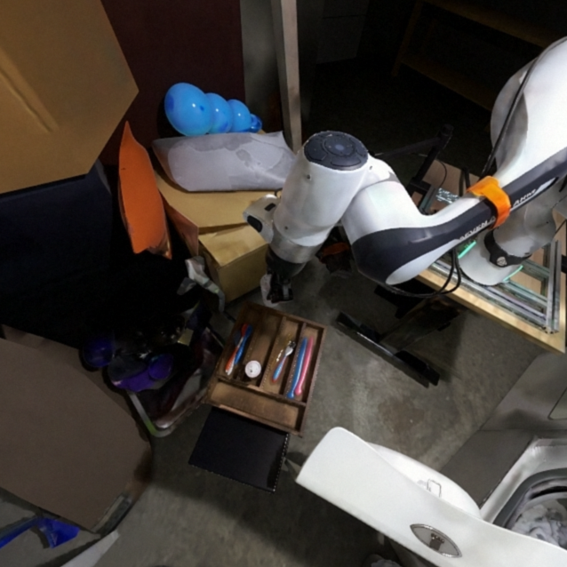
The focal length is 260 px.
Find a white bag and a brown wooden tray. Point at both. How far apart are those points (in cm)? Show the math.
White bag: pixel (197, 163), depth ~ 80.9 cm
Brown wooden tray: pixel (262, 395), depth ~ 74.5 cm
Difference in the image plane ~ 73.4 cm
Depth difference = 80.9 - 74.5 = 6.4 cm
Straight-line distance = sqrt(difference in the image plane**2 + depth difference**2) = sqrt(73.4**2 + 6.4**2) = 73.7 cm
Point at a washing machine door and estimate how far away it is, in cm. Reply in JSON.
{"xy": [353, 477], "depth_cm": 52.0}
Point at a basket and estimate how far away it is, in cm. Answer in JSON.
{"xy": [172, 387], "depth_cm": 106.8}
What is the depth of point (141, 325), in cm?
105.7
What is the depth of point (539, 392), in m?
1.251
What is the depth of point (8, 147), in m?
0.512
